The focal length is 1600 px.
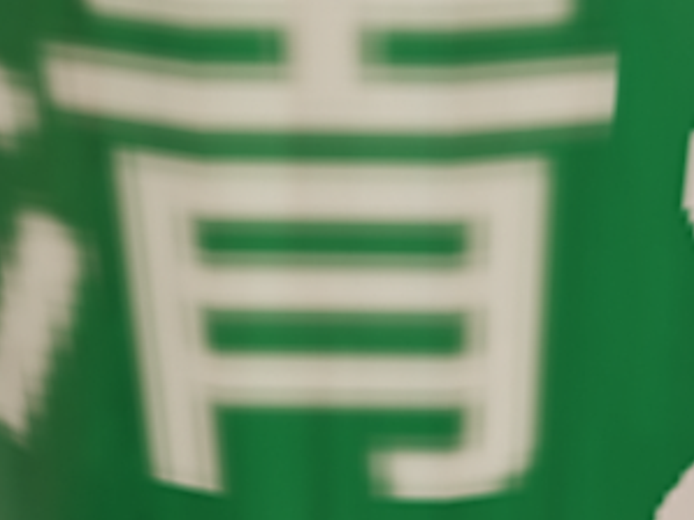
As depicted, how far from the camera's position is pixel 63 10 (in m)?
0.033

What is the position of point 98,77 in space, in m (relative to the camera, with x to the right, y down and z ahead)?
(-0.005, -0.004, 0.033)

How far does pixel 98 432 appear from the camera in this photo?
40 millimetres

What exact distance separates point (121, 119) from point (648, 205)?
0.038 ft

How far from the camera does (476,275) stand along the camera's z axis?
0.116 ft

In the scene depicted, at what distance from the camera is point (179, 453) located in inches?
1.54

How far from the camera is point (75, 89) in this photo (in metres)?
0.034

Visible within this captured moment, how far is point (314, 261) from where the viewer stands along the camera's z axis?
3.5 centimetres

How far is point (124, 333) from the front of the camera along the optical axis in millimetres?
37

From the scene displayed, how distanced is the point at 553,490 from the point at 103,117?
1.4cm

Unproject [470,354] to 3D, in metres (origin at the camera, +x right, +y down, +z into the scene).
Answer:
(0.003, 0.002, 0.036)

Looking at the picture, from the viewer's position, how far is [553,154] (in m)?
0.034

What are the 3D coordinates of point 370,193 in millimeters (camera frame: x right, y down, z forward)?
(1, -1, 34)

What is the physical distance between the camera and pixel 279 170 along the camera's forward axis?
0.034 m
